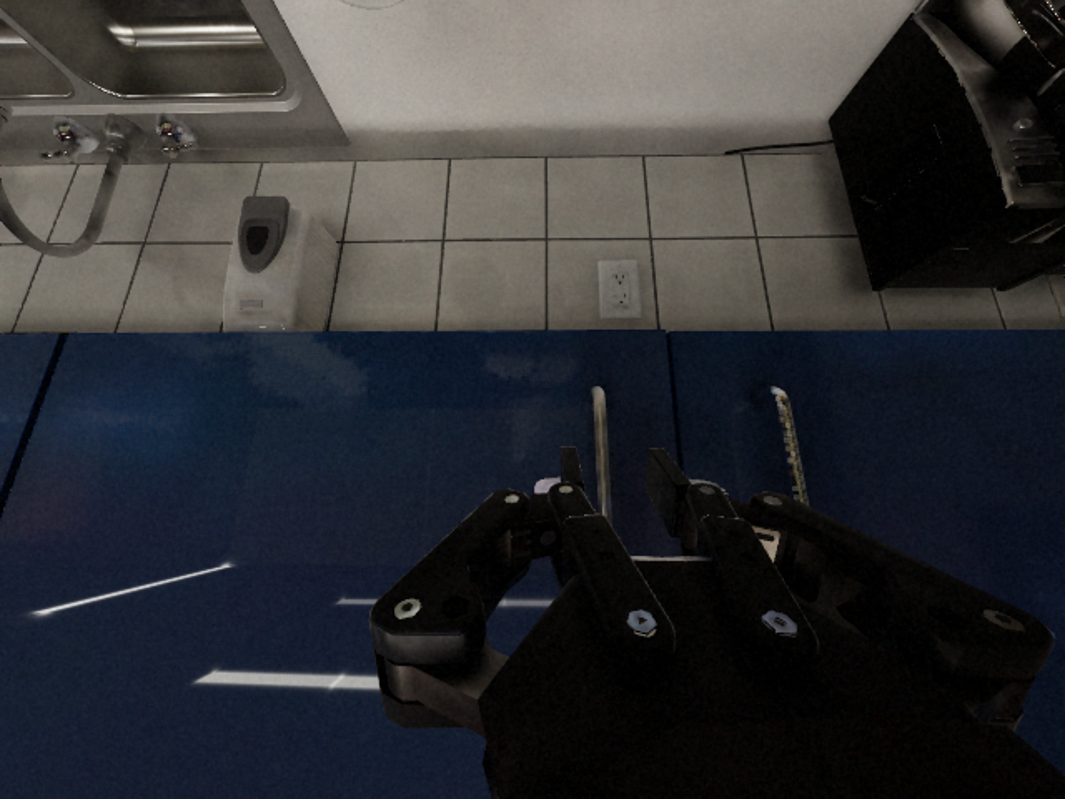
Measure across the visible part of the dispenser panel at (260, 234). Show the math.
True size ≈ 7.5 cm
Opposite edges: (238, 234), (285, 234)
Size in pixels = 285 - 238 = 47 px
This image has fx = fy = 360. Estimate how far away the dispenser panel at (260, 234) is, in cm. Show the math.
Distance = focal length × true size / size in pixels = 360 × 7.5 / 47 = 57.4 cm
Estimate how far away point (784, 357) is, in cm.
24.4
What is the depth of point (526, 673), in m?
0.065
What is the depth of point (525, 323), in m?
0.653
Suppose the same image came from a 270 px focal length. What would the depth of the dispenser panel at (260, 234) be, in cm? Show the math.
Distance = focal length × true size / size in pixels = 270 × 7.5 / 47 = 43.1 cm
